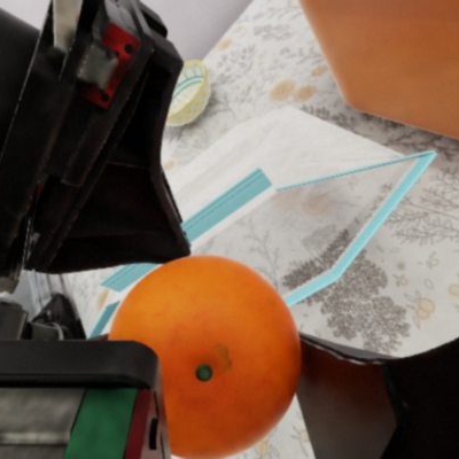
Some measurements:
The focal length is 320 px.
Give the end-effector-frame move to the clear zip top bag at (241,173), all three parts. Report lengths in centimetres.
Answer: The gripper-frame move from the fingertips to the clear zip top bag at (241,173) is 2.7 cm to the right, 1.9 cm up and 13.8 cm forward.
